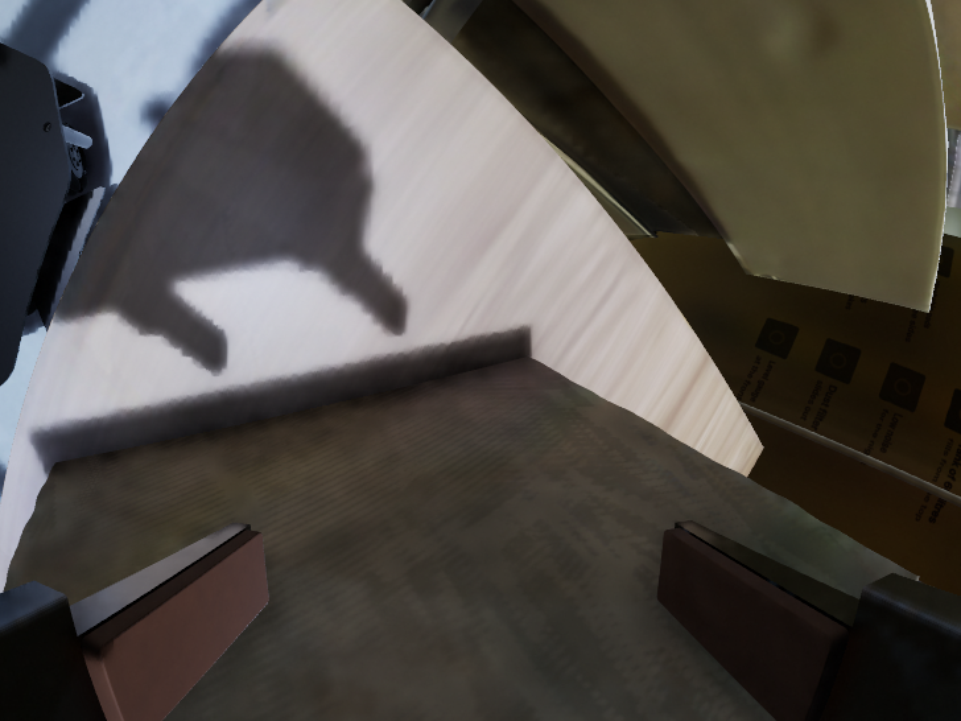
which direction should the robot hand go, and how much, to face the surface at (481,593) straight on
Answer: right 4 mm, then down 12 mm
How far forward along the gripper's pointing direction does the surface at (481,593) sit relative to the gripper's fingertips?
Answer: 19 mm
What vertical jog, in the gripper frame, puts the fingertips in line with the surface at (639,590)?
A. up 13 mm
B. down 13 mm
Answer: B. down 13 mm
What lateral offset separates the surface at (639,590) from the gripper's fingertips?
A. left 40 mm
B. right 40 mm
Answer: B. right 40 mm
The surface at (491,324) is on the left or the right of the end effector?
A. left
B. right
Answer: B. right
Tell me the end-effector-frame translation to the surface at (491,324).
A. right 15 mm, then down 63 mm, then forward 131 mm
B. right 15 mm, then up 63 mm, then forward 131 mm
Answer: B. right 15 mm, then up 63 mm, then forward 131 mm
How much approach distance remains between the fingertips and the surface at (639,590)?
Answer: 15 mm
